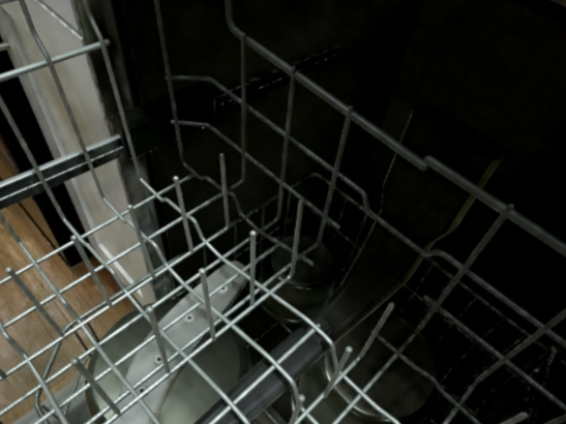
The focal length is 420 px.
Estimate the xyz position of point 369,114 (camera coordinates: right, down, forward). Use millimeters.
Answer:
(166, -183, 817)

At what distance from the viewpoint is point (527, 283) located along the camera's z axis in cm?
80.6

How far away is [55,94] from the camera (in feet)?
1.922

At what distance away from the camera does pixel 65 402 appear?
11.35 inches

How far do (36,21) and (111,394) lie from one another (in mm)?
413

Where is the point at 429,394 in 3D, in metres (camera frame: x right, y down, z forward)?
(0.180, 0.225, 0.499)

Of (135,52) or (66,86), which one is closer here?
(135,52)

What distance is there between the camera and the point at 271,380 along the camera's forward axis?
29.7cm

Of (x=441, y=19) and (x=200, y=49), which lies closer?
(x=200, y=49)

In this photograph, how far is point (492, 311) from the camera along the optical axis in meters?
0.899

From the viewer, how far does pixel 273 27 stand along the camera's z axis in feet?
1.639

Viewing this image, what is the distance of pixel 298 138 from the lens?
68.2 cm

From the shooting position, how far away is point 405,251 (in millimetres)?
316

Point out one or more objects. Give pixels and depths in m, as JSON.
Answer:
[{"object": "dishwasher rack", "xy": [416, 191], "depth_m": 0.287}]

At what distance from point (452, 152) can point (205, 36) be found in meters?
0.292

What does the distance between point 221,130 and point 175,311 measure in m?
0.253

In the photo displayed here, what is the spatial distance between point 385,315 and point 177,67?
318mm

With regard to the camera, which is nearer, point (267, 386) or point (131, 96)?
point (267, 386)
